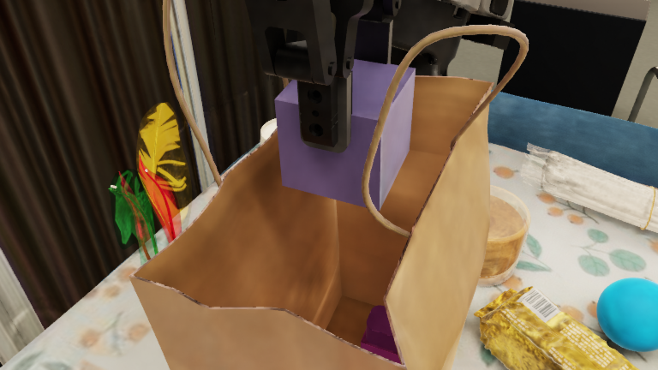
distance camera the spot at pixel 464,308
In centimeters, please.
27.0 cm.
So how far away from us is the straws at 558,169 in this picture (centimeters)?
60.1 cm.
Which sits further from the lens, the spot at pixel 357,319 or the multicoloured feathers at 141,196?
The spot at pixel 357,319.
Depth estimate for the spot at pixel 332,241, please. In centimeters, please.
42.3 cm.
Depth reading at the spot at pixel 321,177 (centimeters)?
25.6 cm.
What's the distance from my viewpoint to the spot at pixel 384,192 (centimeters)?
25.6 cm.
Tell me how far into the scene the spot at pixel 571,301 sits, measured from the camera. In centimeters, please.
51.4 cm.
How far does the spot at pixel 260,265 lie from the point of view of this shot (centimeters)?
31.3 cm.
